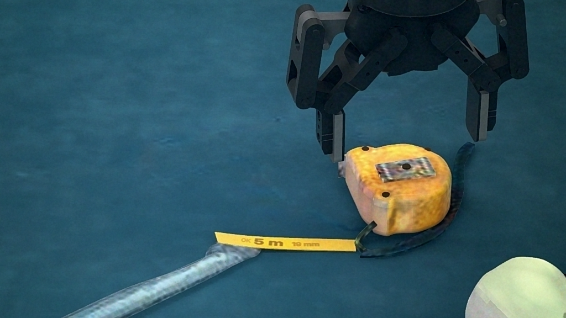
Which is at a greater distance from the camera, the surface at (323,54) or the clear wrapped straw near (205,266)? My answer is the surface at (323,54).
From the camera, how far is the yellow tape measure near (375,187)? Approximately 4.6 ft.
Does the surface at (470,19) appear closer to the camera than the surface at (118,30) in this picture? Yes.
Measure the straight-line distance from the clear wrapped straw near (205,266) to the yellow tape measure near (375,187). Around 0.4 ft.
